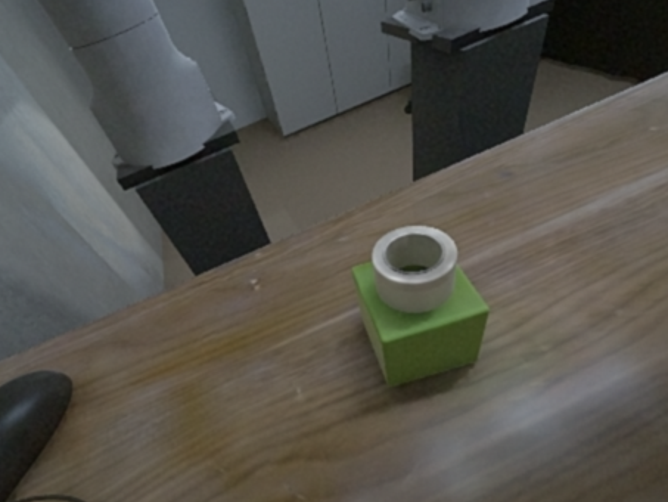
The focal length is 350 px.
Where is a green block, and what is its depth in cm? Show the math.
Position in the image: (440, 332)
Endpoints: (365, 328), (479, 295)
Span in pixels = √((479 - 365)² + (328 - 295)²) = 119 px
Physical span ≈ 6.3 cm
Distance from the camera = focal length · physical span / span in pixels = 350 · 6.3 / 119 = 18.5 cm
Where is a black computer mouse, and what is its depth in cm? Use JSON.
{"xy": [22, 420], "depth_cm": 22.5}
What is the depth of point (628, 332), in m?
0.193
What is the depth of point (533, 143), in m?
0.321
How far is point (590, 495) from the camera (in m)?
0.153
